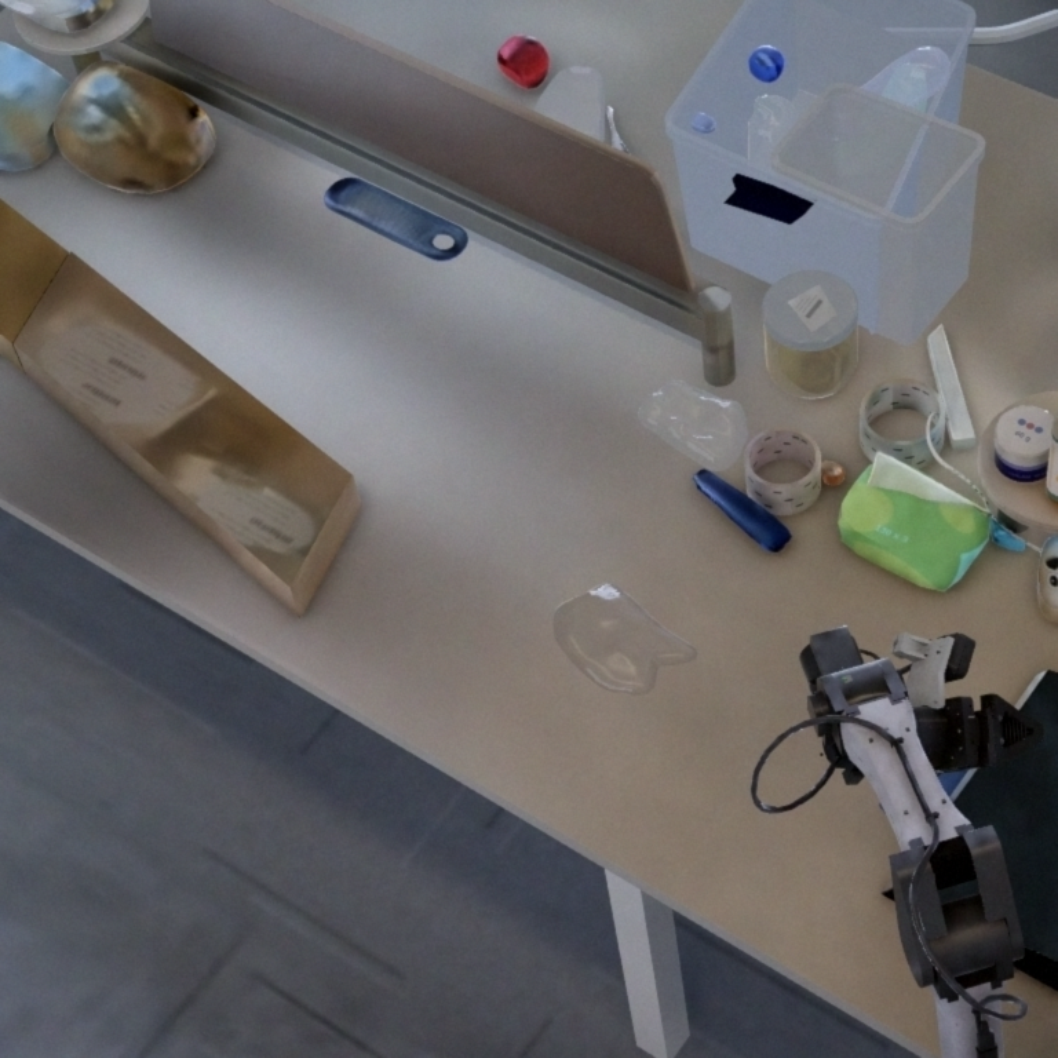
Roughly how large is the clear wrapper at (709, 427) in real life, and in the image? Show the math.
Physical size ≈ 12.3 cm
Edge pixels: (653, 394), (742, 447)
Apparent size = √((742 − 653)² + (447 − 394)²) = 104 px
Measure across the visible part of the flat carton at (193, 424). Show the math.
Physical size ≈ 15.7 cm
Edge pixels: (144, 480), (233, 380)
Apparent size = √((233 − 144)² + (480 − 380)²) = 134 px
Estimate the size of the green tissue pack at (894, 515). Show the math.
Physical size ≈ 15.9 cm
Edge pixels: (849, 490), (973, 559)
Apparent size = √((973 − 849)² + (559 − 490)²) = 142 px
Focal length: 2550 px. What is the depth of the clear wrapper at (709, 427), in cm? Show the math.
Depth = focal length × physical size ÷ apparent size = 2550 × 12.3 ÷ 104 = 301.6 cm
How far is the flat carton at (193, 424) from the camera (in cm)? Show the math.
Depth = focal length × physical size ÷ apparent size = 2550 × 15.7 ÷ 134 = 298.8 cm
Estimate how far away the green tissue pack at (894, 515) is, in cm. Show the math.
Depth = focal length × physical size ÷ apparent size = 2550 × 15.9 ÷ 142 = 285.5 cm
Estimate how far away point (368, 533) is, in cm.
293.4
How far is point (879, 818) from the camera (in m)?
2.651
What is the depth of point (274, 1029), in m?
3.412
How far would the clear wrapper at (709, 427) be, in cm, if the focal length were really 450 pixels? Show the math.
Depth = focal length × physical size ÷ apparent size = 450 × 12.3 ÷ 104 = 53.2 cm
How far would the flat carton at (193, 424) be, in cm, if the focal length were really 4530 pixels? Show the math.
Depth = focal length × physical size ÷ apparent size = 4530 × 15.7 ÷ 134 = 530.8 cm
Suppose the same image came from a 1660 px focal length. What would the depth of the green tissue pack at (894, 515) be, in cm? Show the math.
Depth = focal length × physical size ÷ apparent size = 1660 × 15.9 ÷ 142 = 185.9 cm
